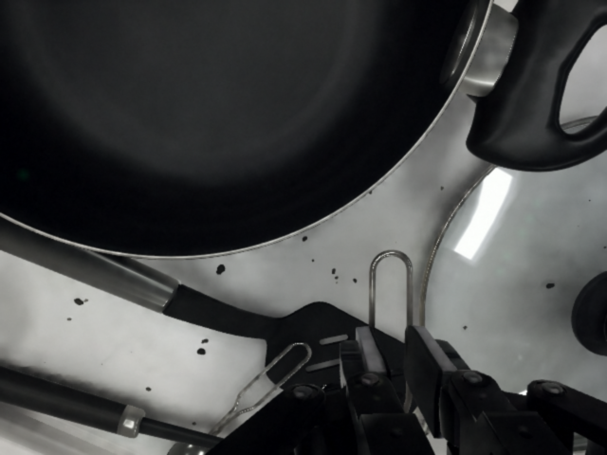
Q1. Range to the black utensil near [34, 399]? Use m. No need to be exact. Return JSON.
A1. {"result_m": 0.27}

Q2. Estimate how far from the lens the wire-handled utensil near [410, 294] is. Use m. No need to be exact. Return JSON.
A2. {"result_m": 0.16}

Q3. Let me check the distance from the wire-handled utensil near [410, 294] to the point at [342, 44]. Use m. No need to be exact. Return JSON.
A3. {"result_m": 0.17}

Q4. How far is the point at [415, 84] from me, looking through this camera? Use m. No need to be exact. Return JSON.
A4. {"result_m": 0.21}

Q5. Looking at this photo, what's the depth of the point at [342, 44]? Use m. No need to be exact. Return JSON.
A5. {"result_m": 0.26}

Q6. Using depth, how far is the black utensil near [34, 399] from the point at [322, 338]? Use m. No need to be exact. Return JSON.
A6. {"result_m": 0.18}

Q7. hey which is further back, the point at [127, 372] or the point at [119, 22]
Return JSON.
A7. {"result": "point at [127, 372]"}

